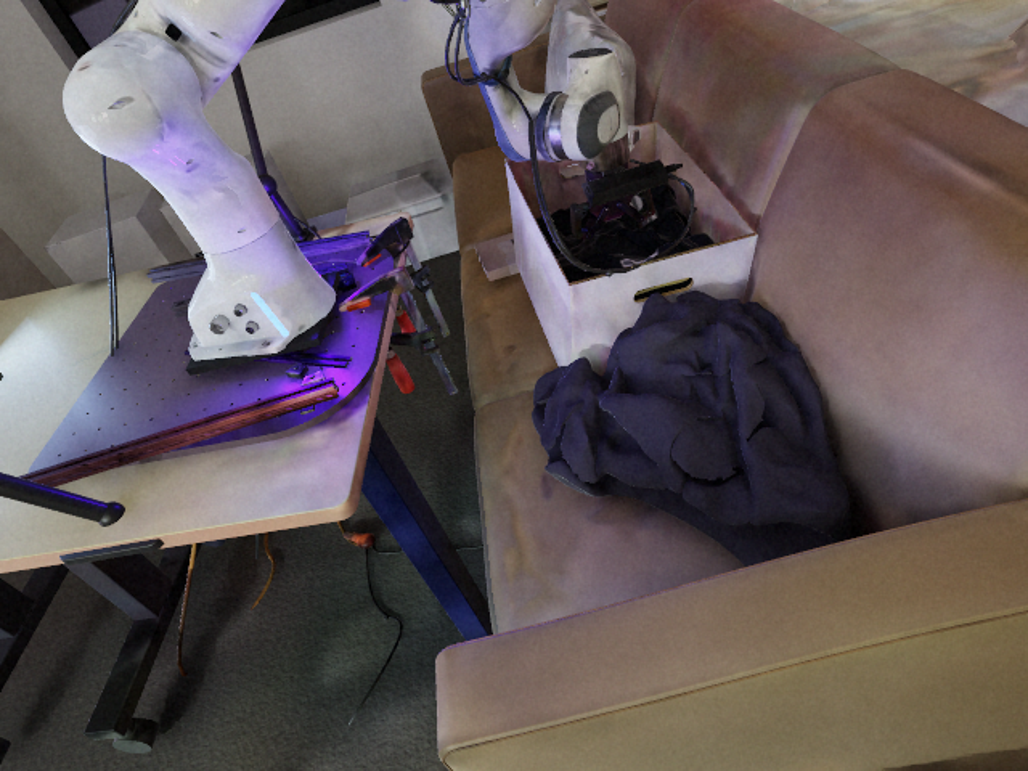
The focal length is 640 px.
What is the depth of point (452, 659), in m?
0.605
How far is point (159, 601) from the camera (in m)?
1.430
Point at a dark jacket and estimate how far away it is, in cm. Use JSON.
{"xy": [715, 408], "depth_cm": 89.2}
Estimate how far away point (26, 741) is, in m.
1.465
